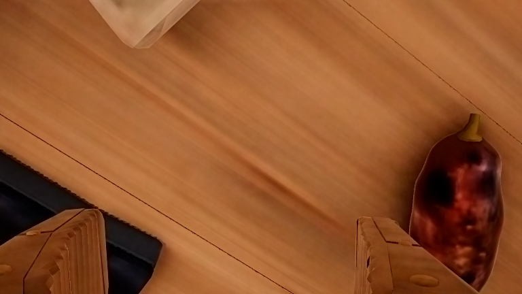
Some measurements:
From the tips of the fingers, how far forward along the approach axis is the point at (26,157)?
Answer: 4.8 inches.
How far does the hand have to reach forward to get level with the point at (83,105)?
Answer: 4.4 inches.
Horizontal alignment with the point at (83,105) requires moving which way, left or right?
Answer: Left.
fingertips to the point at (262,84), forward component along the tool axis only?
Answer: 4.2 inches.
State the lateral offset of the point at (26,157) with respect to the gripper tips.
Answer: 4.7 inches to the left.
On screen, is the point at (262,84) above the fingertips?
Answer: Yes.
